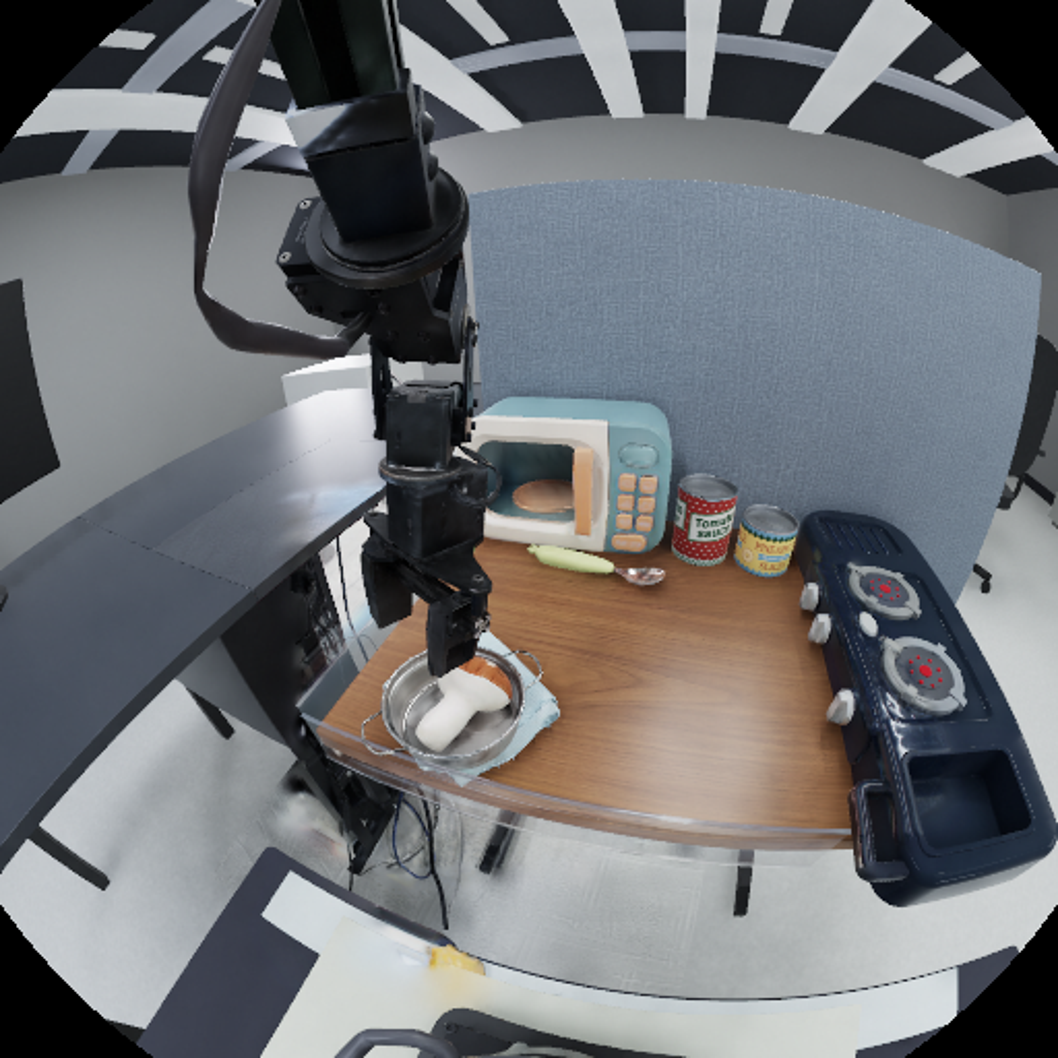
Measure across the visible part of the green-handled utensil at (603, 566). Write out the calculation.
Physical size ≈ 14.6 cm
Endpoints: (529, 550), (660, 579)
Size in pixels = √((660 - 529)² + (579 - 550)²) = 134 px
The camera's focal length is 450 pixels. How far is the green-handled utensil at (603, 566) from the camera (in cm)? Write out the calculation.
Distance = focal length · physical size / size in pixels = 450 · 14.6 / 134 = 49.0 cm
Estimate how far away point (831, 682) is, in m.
0.297
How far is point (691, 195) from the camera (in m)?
0.368
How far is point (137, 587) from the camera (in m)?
0.382
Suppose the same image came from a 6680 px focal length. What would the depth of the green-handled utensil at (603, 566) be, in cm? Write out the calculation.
Distance = focal length · physical size / size in pixels = 6680 · 14.6 / 134 = 727.8 cm
